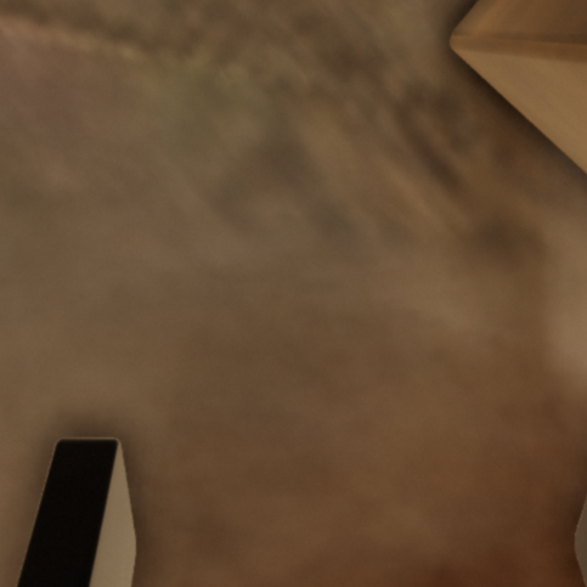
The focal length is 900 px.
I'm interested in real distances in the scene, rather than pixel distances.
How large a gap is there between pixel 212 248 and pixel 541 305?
45 millimetres

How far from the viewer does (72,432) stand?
0.122m

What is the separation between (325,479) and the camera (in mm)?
127

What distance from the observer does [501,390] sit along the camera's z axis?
126 millimetres

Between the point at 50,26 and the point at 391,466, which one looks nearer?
the point at 50,26

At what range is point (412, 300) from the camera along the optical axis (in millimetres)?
121

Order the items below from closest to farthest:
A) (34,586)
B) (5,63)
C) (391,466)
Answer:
(34,586)
(5,63)
(391,466)

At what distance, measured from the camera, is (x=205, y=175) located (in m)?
0.113

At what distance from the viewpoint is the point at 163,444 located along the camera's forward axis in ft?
0.405

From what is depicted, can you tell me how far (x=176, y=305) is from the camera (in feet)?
0.387

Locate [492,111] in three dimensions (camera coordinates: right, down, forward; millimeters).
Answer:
(25, -23, 114)

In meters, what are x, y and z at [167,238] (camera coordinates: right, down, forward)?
(-0.016, -0.007, 0.115)

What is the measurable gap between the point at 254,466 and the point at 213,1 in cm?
6.2

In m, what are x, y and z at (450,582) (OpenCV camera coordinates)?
(0.023, 0.043, 0.134)

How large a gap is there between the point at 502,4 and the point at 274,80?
29mm

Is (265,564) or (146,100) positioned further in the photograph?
(265,564)

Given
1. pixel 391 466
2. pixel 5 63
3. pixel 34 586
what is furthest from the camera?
pixel 391 466

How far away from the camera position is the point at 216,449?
12.4cm

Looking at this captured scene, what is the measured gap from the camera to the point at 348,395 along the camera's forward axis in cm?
12.4

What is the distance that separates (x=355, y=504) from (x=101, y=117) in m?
0.064

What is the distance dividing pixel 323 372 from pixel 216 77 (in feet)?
0.137

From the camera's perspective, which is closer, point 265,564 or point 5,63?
point 5,63
